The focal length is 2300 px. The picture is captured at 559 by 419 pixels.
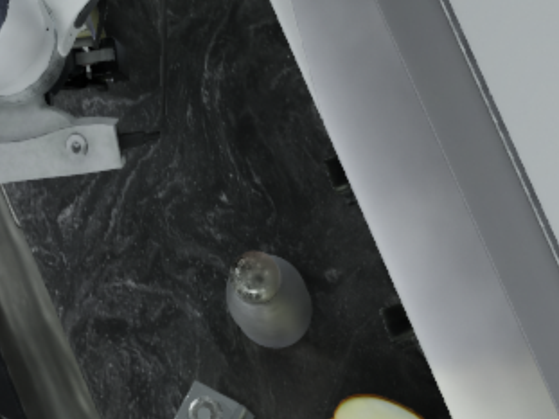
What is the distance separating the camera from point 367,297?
2146 mm

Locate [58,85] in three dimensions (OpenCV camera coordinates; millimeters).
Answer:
(-173, -97, 1807)

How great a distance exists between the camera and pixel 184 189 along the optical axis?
2.18 meters

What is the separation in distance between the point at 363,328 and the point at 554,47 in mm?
1412

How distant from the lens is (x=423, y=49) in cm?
74.1

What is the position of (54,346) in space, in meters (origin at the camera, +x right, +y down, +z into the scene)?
(-0.298, 0.181, 3.037)

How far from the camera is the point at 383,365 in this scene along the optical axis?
2134 mm

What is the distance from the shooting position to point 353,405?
2074 millimetres

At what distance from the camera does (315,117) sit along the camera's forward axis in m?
2.18

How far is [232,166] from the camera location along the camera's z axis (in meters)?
2.18

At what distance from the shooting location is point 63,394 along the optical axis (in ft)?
9.93

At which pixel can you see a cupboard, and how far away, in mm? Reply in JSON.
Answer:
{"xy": [383, 105], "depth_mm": 924}
